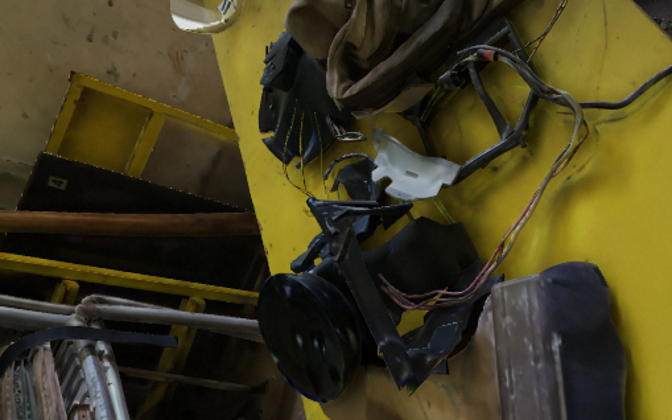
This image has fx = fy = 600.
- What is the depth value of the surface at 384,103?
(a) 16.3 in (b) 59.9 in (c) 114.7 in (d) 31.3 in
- (a) 16.3 in
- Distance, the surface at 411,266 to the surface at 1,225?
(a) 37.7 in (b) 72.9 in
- (a) 37.7 in
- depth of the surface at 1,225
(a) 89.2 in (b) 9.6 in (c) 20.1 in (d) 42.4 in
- (d) 42.4 in
